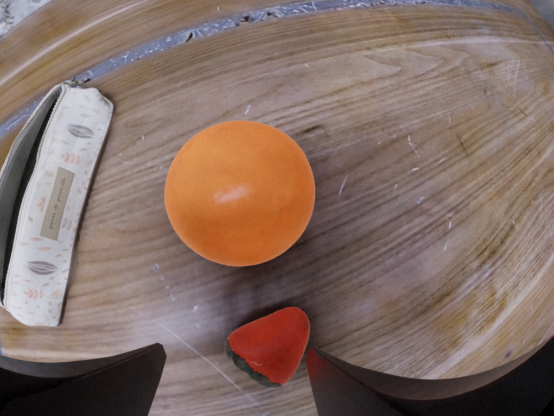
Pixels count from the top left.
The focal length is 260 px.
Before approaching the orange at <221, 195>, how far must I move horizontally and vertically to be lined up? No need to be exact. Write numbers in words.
left zero centimetres / up seven centimetres
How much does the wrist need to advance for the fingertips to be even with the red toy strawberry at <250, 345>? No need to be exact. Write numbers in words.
one centimetre
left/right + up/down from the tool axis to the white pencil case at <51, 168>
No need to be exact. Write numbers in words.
left thirteen centimetres / up seven centimetres
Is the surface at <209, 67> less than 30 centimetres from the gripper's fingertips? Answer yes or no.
yes
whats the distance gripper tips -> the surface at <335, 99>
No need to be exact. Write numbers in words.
nineteen centimetres
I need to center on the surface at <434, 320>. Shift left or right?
right
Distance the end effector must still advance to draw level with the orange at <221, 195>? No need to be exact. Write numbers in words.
two centimetres
